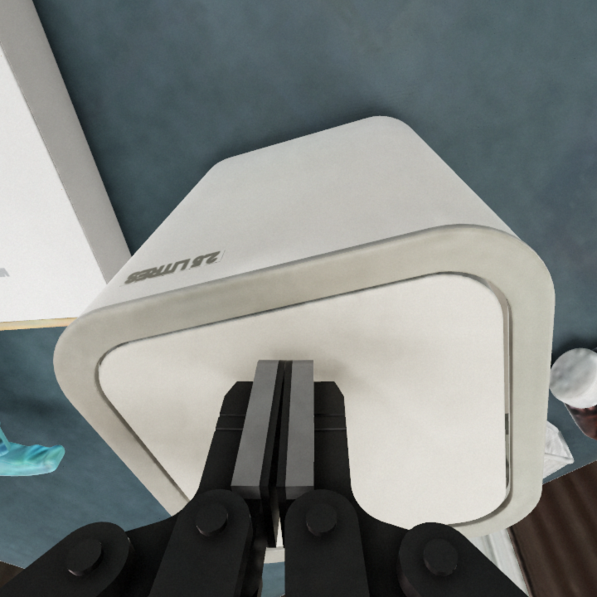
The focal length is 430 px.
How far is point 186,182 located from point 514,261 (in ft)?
0.675

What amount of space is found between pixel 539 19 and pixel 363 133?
0.332 feet

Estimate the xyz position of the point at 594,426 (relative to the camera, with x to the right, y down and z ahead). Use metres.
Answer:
(0.202, 0.087, 0.276)

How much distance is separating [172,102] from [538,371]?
21.7 centimetres

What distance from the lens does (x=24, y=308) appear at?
26.4cm

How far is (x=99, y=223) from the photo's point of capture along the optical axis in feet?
0.831

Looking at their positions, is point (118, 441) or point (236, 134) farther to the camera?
point (236, 134)

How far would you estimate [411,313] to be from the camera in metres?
0.107

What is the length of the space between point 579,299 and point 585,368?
4.7 centimetres

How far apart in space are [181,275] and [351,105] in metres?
0.160

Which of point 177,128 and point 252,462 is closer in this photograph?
point 252,462

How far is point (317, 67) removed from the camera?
0.225m

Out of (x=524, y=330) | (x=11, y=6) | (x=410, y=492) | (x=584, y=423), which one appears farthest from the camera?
(x=584, y=423)

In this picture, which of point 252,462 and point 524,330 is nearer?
point 252,462

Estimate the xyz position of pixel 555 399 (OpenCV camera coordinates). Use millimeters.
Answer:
(211, 83, 336)

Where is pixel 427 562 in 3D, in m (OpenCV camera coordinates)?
(0.019, 0.039, 0.059)

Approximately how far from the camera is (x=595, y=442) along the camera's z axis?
362 mm

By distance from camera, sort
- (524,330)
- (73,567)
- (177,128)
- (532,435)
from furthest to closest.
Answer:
(177,128) → (532,435) → (524,330) → (73,567)

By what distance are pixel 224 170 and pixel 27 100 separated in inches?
3.45

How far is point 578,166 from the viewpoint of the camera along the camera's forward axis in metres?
0.241

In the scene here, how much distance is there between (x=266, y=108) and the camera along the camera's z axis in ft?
0.774

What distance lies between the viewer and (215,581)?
0.060 m

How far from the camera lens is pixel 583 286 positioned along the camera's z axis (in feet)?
0.919
